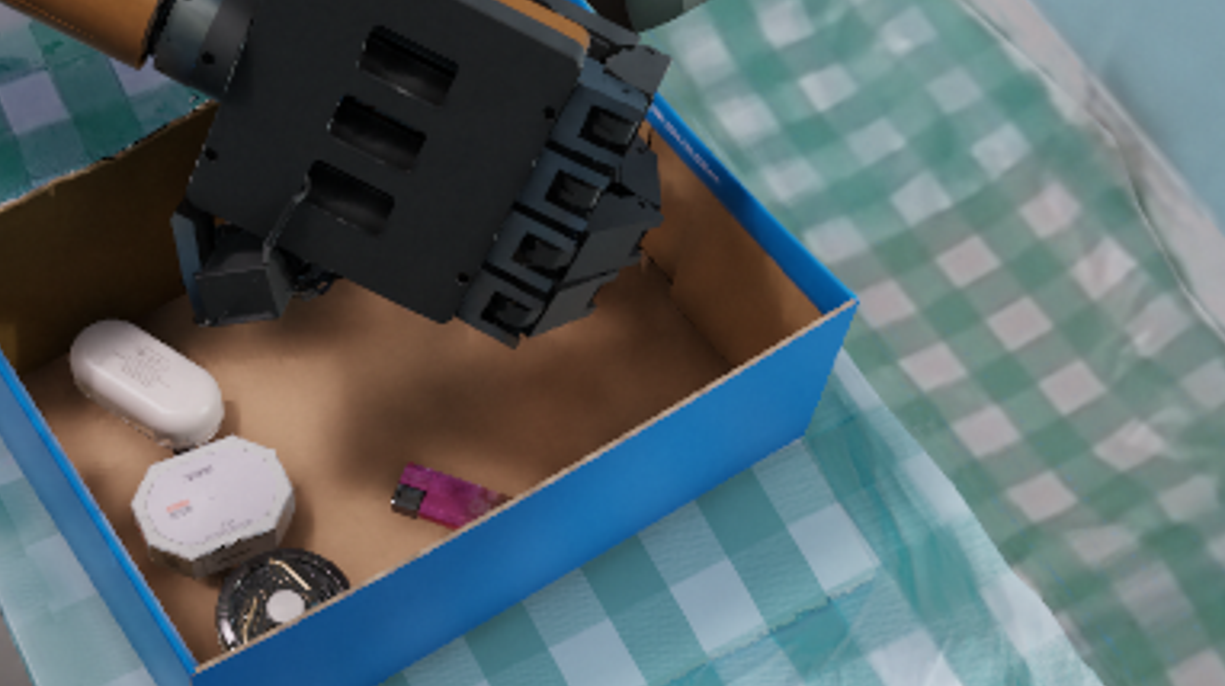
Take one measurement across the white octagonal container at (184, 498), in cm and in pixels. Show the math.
Real size ≈ 6.8 cm
Edges: (141, 535), (286, 477)
Apparent size = √((286 − 141)² + (535 − 477)²) = 156 px
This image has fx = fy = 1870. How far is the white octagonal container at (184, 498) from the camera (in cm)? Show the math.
Distance = focal length × real size ÷ apparent size = 1870 × 6.8 ÷ 156 = 81.5 cm
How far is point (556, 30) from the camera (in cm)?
69.9
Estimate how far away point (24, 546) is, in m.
0.83
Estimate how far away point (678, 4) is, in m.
1.77
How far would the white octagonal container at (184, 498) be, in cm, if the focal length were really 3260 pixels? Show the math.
Distance = focal length × real size ÷ apparent size = 3260 × 6.8 ÷ 156 = 142.1 cm
